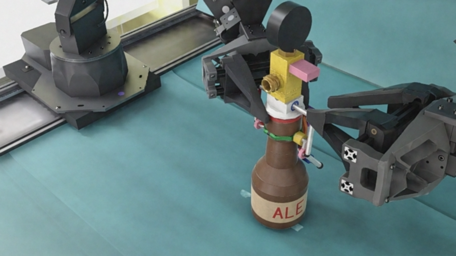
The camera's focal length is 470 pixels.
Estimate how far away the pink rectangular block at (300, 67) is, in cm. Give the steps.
Actual size ≈ 3.0 cm
Endpoints: (292, 63), (316, 77)
Size in pixels = √((316 − 292)² + (77 − 63)²) = 28 px
Depth = focal length × actual size / size in pixels = 470 × 3.0 / 28 = 50.4 cm
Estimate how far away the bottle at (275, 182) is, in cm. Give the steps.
Actual size ≈ 7.3 cm
Endpoints: (251, 179), (308, 186)
Size in pixels = √((308 − 251)² + (186 − 179)²) = 57 px
Depth = focal length × actual size / size in pixels = 470 × 7.3 / 57 = 60.2 cm
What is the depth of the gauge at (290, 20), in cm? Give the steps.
Actual size ≈ 4.9 cm
Endpoints: (277, 48), (299, 4)
Size in pixels = √((299 − 277)² + (48 − 4)²) = 49 px
Depth = focal length × actual size / size in pixels = 470 × 4.9 / 49 = 47.0 cm
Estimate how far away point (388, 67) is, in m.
0.894
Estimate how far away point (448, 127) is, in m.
0.357
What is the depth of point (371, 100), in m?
0.436
